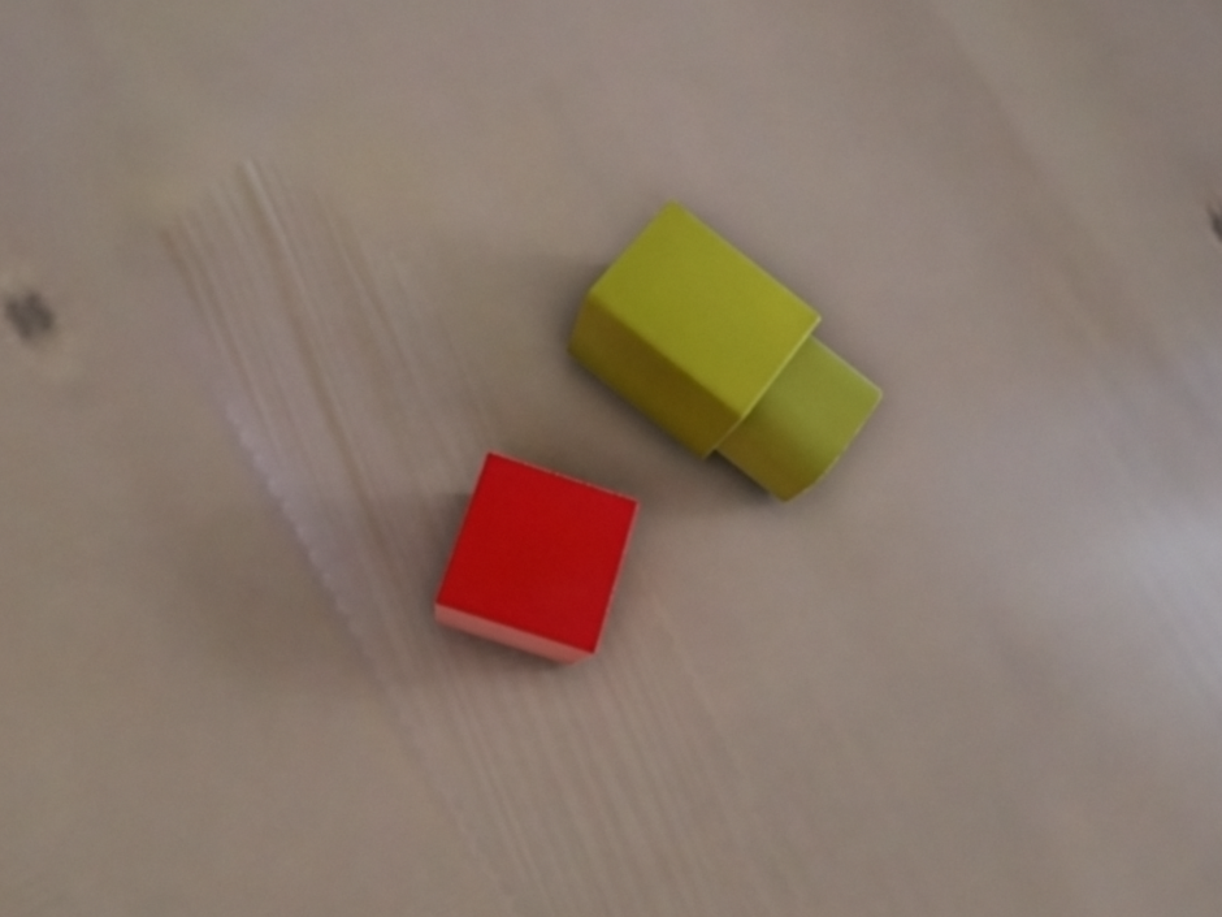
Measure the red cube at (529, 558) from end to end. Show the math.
Real span ≈ 3.0 cm
Opposite edges: (459, 535), (614, 587)
Span in pixels = √((614 − 459)² + (587 − 535)²) = 163 px
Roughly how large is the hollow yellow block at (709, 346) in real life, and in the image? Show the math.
Real span ≈ 6.1 cm
Opposite edges: (609, 267), (843, 452)
Span in pixels = √((843 − 609)² + (452 − 267)²) = 298 px
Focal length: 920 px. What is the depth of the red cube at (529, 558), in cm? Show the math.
Depth = focal length × real span / span in pixels = 920 × 3.0 / 163 = 16.9 cm
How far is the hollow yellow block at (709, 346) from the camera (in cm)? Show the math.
Depth = focal length × real span / span in pixels = 920 × 6.1 / 298 = 18.8 cm
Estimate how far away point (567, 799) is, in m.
0.188
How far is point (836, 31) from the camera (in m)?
0.255
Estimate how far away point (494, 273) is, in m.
0.217
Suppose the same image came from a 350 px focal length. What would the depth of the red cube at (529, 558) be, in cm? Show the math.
Depth = focal length × real span / span in pixels = 350 × 3.0 / 163 = 6.4 cm
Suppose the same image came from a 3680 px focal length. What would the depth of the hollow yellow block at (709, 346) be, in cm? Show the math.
Depth = focal length × real span / span in pixels = 3680 × 6.1 / 298 = 75.3 cm
